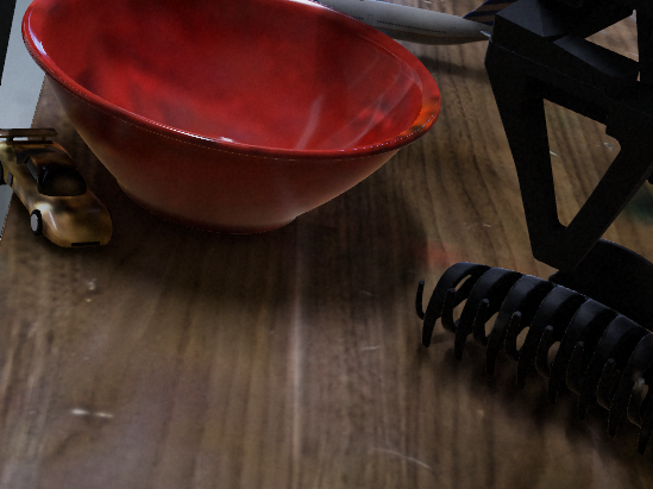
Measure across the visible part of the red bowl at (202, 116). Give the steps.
Physical span ≈ 13.8 cm
Edges: (32, 58), (398, 149)
Apparent span = √((398 − 32)² + (149 − 58)²) = 377 px
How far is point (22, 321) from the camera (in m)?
0.738
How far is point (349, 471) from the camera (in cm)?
70.4
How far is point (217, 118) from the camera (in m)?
0.889
